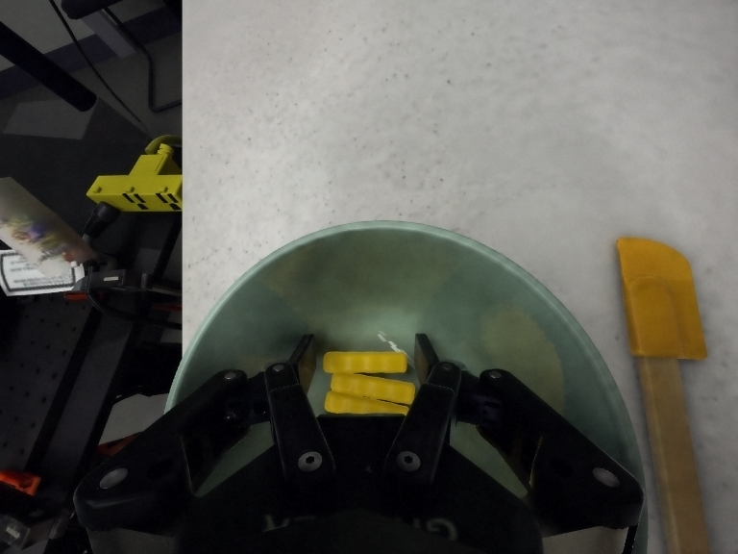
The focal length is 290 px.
What's the distance to the spatula at 672,330 from the camera position? Reply in plain English.

15.7 centimeters from the camera.

At what distance from the camera does the spot at 491,187 appear? Reply in plain English.

20.7 centimeters from the camera.

What's the distance to the spot at 591,141 from the camera position? Reply in plain English.

Around 20.1 centimeters.

What depth would a depth sensor at the camera report for the spot at 70,188? Reply in plain English.

Approximately 40.2 centimeters.

Of the spot at 59,241 and the spot at 66,147, which sits deeper in the scene? Reply in plain English.

The spot at 66,147 is further away.

How far off is the spot at 602,440 from whoever took this picture? Reply in plain English.

The camera is 9.3 centimeters from the spot at 602,440.

Give me the depth of the spot at 405,222. Reply in plain English.

The spot at 405,222 sits about 11.6 centimeters away.

